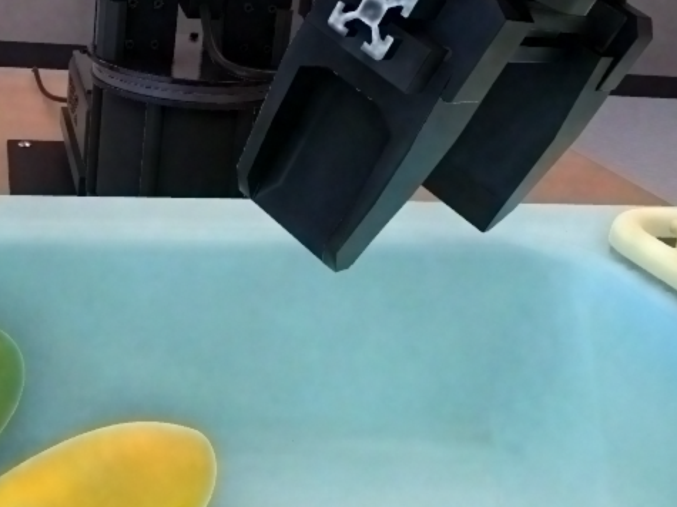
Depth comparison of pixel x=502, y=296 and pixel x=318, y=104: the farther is pixel x=502, y=296.
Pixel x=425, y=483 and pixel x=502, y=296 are 2.1 inches apart.
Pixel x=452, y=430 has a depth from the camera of 11.2 inches.
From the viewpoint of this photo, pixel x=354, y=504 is 9.9 inches away.
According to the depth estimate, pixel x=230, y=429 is 10.3 inches from the camera.
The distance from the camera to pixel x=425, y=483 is 10.4 inches.
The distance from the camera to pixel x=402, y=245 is 10.5 inches.
